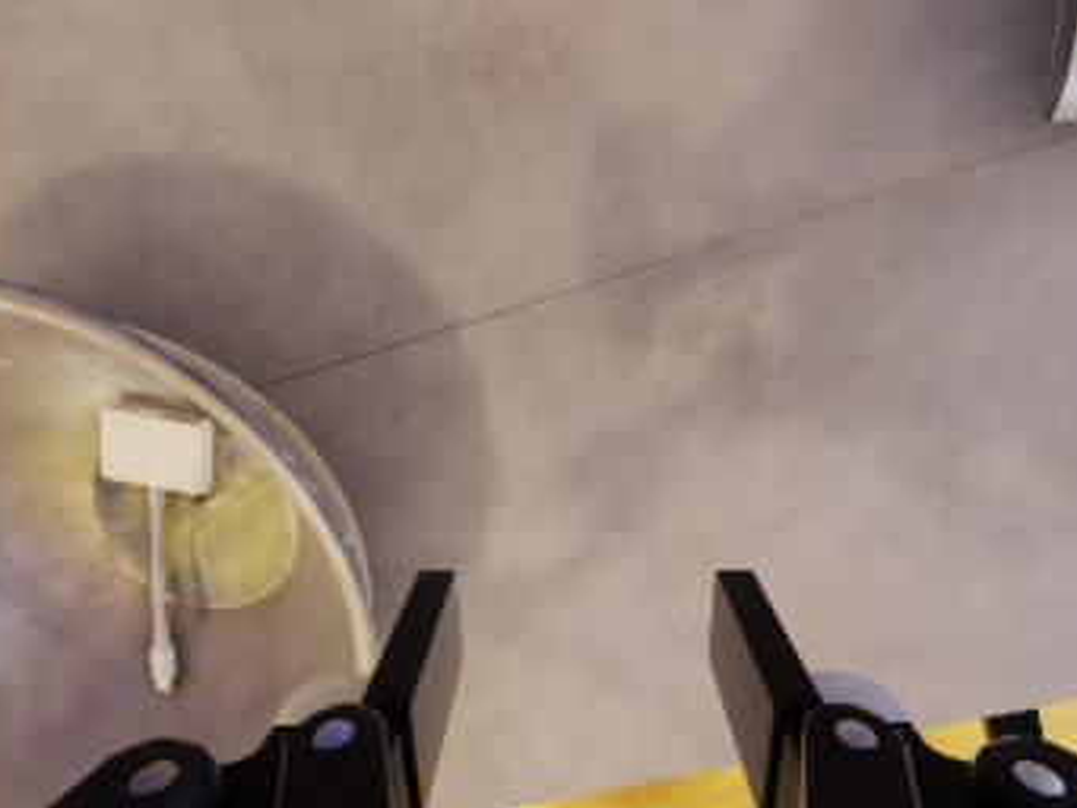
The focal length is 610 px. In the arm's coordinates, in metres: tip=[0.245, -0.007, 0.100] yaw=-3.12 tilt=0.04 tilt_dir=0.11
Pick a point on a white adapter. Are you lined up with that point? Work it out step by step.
White adapter: at (144, 435)
Spot straight below the gripper: (590, 438)
Error right in the image ≈ -0.158 m
Error up in the image ≈ 0.003 m
Image right, in the arm's axes = (cos(yaw), sin(yaw)) = (cos(-3.12), sin(-3.12)) = (-1.000, -0.022)
Image up, in the arm's axes = (-sin(yaw), cos(yaw)) = (0.022, -1.000)
Move = error right × image right + error up × image up = -0.158 × (-1.000, -0.022) + 0.003 × (0.022, -1.000) = (0.158, 0.000) m
Goal = tip + move = (0.245, -0.007) + (0.158, 0.000) = (0.403, -0.007) m
Length of the move = √(0.158² + 0.000²) = 0.158 m
Lined up (within 0.02 m)? 0.158 ≥ 0.02, so no
